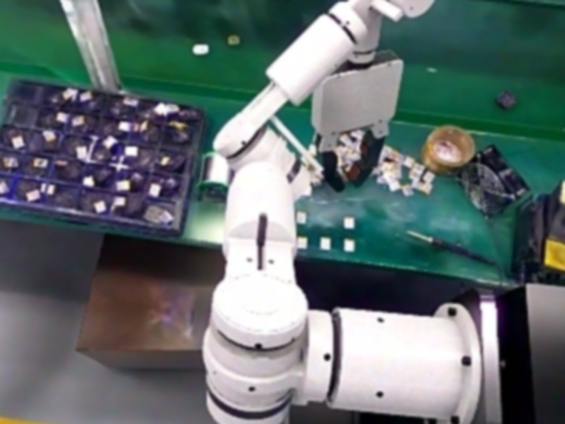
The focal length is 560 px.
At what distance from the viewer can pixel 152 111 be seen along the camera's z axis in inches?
47.91

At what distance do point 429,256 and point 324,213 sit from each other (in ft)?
0.773

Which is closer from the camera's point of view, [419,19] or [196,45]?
[196,45]

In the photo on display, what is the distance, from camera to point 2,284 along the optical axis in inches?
71.37

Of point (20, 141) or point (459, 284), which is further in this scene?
point (459, 284)

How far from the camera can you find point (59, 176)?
1.149 m

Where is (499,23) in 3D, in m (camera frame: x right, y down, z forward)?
(0.522, -0.455, 1.454)

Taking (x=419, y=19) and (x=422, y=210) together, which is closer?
(x=422, y=210)

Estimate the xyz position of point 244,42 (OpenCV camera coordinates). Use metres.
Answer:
(-0.095, -0.406, 1.369)

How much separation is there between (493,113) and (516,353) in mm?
875

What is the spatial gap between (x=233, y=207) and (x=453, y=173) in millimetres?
694

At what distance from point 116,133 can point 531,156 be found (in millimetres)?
920

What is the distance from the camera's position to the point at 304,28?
139.9cm

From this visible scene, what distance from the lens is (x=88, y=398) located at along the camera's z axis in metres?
1.707

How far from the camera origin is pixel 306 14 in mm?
1415

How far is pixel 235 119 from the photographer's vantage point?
0.903m

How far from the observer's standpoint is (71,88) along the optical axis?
1216mm

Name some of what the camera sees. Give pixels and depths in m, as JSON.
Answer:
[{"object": "black tray", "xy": [22, 93], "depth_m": 1.214}]
